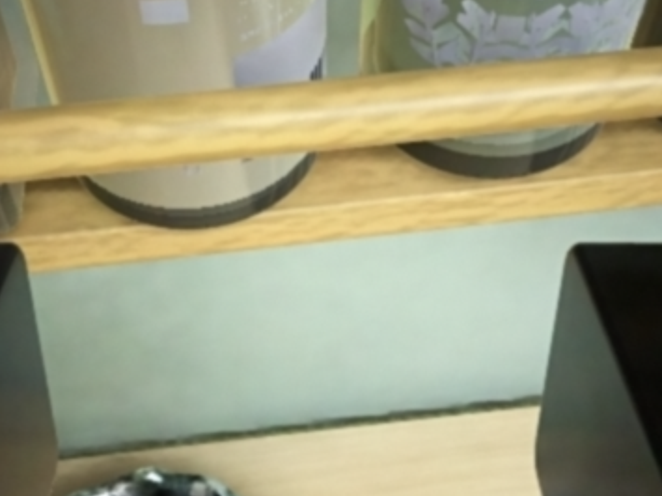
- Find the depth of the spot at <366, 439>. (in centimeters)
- It's roughly 38 centimetres from the lens.
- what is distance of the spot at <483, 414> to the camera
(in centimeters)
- It's about 39 centimetres away.
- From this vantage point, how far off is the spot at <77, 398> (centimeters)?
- Looks like 36 centimetres.
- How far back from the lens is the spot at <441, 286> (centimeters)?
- Roughly 33 centimetres.
